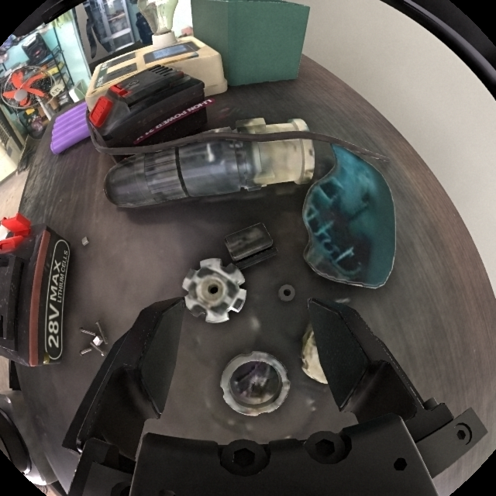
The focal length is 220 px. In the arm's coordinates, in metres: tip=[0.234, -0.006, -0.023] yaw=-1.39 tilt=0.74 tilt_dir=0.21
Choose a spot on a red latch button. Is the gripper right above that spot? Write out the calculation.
Red latch button: pixel (19, 229)
Spot straight below the gripper: (245, 311)
Offset right in the picture ~ -0.180 m
Offset up in the picture ~ 0.040 m
Picture right, in the arm's axes = (cos(yaw), sin(yaw)) = (cos(-1.39), sin(-1.39)) = (0.180, -0.984)
Picture up, in the arm's axes = (-sin(yaw), cos(yaw)) = (0.984, 0.180)
Move = offset right * picture right + offset up * picture up = -0.180 * (0.180, -0.984) + 0.040 * (0.984, 0.180) = (0.007, 0.184) m
Goal = tip + move = (0.234, -0.006) + (0.007, 0.184) = (0.241, 0.178) m
Distance to move = sqrt(0.007**2 + 0.184**2) = 0.184 m
Lined up (within 0.02 m)? 0.184 >= 0.02, so no
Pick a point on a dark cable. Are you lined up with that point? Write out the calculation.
Dark cable: pixel (307, 136)
Spot straight below the gripper: (245, 311)
Offset right in the picture ~ 0.036 m
Offset up in the picture ~ 0.095 m
Picture right, in the arm's axes = (cos(yaw), sin(yaw)) = (cos(-1.39), sin(-1.39)) = (0.180, -0.984)
Picture up, in the arm's axes = (-sin(yaw), cos(yaw)) = (0.984, 0.180)
Move = offset right * picture right + offset up * picture up = 0.036 * (0.180, -0.984) + 0.095 * (0.984, 0.180) = (0.100, -0.018) m
Goal = tip + move = (0.234, -0.006) + (0.100, -0.018) = (0.334, -0.024) m
Distance to move = sqrt(0.100**2 + (-0.018)**2) = 0.102 m
Lined up (within 0.02 m)? 0.102 >= 0.02, so no
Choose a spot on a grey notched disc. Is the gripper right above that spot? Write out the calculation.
Grey notched disc: pixel (198, 298)
Spot straight below the gripper: (245, 311)
Offset right in the picture ~ -0.030 m
Offset up in the picture ~ 0.007 m
Picture right, in the arm's axes = (cos(yaw), sin(yaw)) = (cos(-1.39), sin(-1.39)) = (0.180, -0.984)
Picture up, in the arm's axes = (-sin(yaw), cos(yaw)) = (0.984, 0.180)
Move = offset right * picture right + offset up * picture up = -0.030 * (0.180, -0.984) + 0.007 * (0.984, 0.180) = (0.001, 0.031) m
Goal = tip + move = (0.234, -0.006) + (0.001, 0.031) = (0.235, 0.025) m
Distance to move = sqrt(0.001**2 + 0.031**2) = 0.031 m
Lined up (within 0.02 m)? 0.031 >= 0.02, so no
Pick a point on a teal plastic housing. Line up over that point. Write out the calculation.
Teal plastic housing: pixel (338, 242)
Spot straight below the gripper: (245, 311)
Offset right in the picture ~ 0.062 m
Offset up in the picture ~ 0.043 m
Picture right, in the arm's axes = (cos(yaw), sin(yaw)) = (cos(-1.39), sin(-1.39)) = (0.180, -0.984)
Picture up, in the arm's axes = (-sin(yaw), cos(yaw)) = (0.984, 0.180)
Move = offset right * picture right + offset up * picture up = 0.062 * (0.180, -0.984) + 0.043 * (0.984, 0.180) = (0.053, -0.053) m
Goal = tip + move = (0.234, -0.006) + (0.053, -0.053) = (0.287, -0.059) m
Distance to move = sqrt(0.053**2 + (-0.053)**2) = 0.075 m
Lined up before the move (within 0.02 m)? 0.075 >= 0.02, so no
